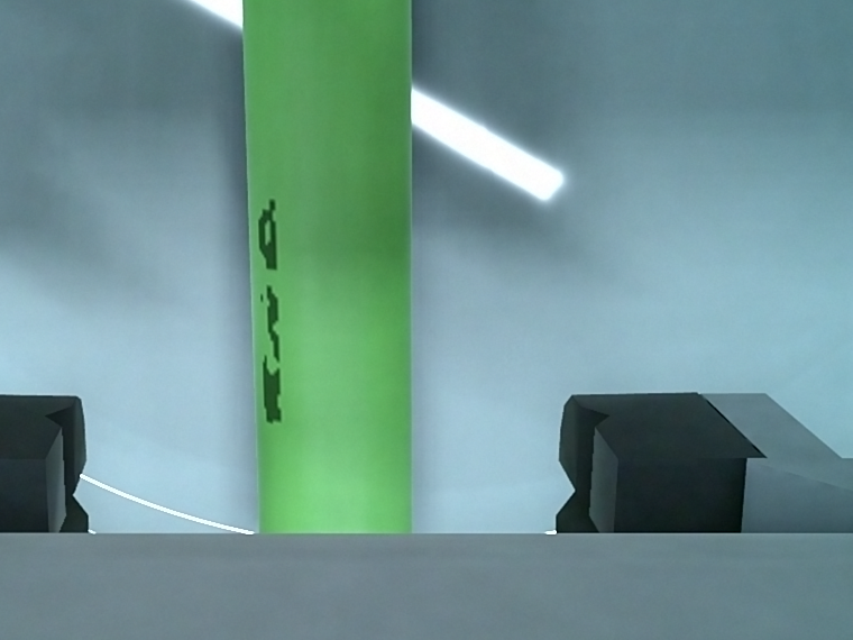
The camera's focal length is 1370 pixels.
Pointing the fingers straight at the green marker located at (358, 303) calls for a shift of 0.4cm right and 1.0cm up.
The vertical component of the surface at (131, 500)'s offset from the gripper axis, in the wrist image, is 2.0cm down.
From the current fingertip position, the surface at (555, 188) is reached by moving 2.6cm right, 1.7cm up and 4.1cm forward.
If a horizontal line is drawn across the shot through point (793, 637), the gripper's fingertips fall above it.
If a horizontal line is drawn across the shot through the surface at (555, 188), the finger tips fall below it.
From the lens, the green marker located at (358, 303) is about 12.2cm away.
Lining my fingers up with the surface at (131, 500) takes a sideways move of 2.0cm left.
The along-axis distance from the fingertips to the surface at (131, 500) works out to 4.6cm.
